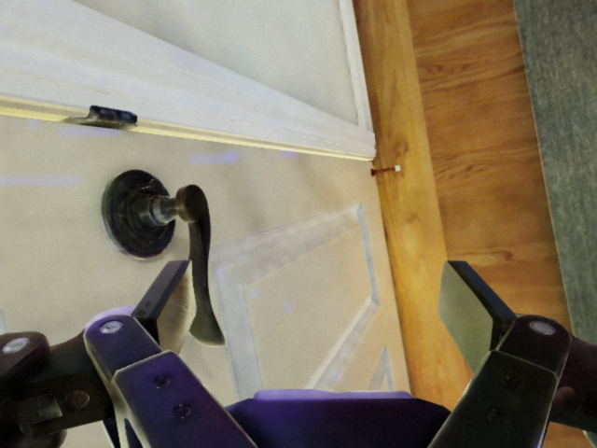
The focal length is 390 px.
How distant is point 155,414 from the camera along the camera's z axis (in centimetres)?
6.1

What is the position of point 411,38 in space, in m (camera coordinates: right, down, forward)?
(0.302, -0.494, 1.040)

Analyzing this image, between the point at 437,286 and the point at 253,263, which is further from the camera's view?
the point at 437,286

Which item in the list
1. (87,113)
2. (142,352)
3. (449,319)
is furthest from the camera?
(87,113)

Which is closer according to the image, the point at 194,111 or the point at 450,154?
the point at 194,111

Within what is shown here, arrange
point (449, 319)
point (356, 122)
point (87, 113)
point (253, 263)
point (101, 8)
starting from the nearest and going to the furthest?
point (449, 319)
point (87, 113)
point (101, 8)
point (253, 263)
point (356, 122)

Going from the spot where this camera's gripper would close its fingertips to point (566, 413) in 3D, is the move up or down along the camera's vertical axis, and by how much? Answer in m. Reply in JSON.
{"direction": "down", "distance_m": 0.024}

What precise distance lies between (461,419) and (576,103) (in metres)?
1.108

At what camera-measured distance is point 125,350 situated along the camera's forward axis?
8.2cm

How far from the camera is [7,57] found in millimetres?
207

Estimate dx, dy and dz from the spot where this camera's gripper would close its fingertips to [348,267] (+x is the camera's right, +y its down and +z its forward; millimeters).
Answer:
(89, 65, 599)

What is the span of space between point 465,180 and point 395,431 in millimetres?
1068

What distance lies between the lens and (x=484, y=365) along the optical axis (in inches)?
2.84

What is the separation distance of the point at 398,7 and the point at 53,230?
1.083 meters

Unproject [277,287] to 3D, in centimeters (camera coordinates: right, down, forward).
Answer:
(-2.5, 7.7, 47.0)

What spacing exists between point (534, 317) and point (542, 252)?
1.055m

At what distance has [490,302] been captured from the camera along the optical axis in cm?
10.6

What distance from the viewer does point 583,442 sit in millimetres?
1005

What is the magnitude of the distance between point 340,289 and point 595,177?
2.315ft

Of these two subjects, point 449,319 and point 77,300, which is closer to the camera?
point 449,319

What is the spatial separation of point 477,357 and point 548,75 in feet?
3.489

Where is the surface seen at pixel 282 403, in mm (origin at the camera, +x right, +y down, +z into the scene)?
(-3, 33, 72)

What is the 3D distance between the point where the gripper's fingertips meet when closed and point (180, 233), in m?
0.205

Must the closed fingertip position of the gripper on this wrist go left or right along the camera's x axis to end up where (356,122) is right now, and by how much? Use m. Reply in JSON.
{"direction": "right", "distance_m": 0.140}

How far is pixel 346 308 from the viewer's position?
702mm

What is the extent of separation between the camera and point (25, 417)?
85 mm

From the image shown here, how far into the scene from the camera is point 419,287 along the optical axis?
1.115 m
